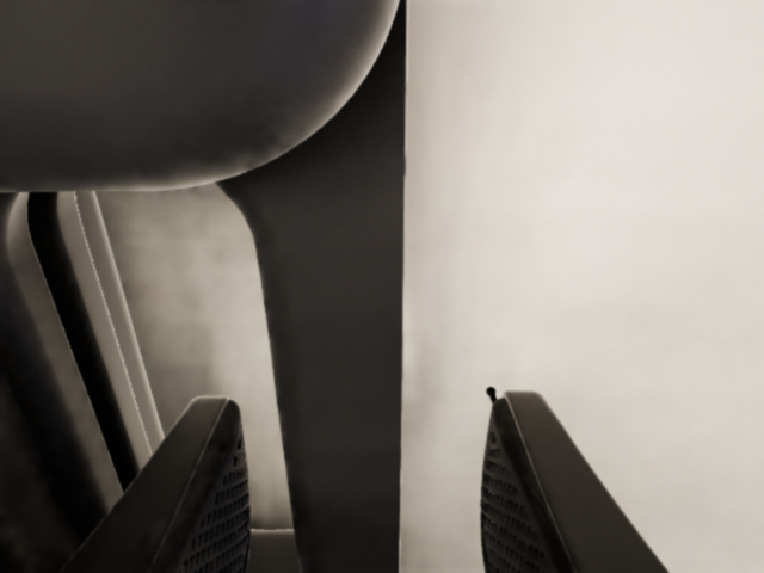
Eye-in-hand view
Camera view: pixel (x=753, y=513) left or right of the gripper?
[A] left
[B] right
[B]

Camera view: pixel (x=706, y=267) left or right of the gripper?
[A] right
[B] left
[A]

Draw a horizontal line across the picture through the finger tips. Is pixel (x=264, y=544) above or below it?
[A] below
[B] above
[A]

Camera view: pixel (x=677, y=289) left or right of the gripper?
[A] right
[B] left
[A]

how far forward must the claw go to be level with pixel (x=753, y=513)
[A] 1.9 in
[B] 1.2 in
[B]

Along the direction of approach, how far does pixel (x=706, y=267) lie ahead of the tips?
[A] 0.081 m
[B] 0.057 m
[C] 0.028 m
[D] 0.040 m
[C]

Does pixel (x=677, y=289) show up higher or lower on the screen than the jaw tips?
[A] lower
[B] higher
[B]

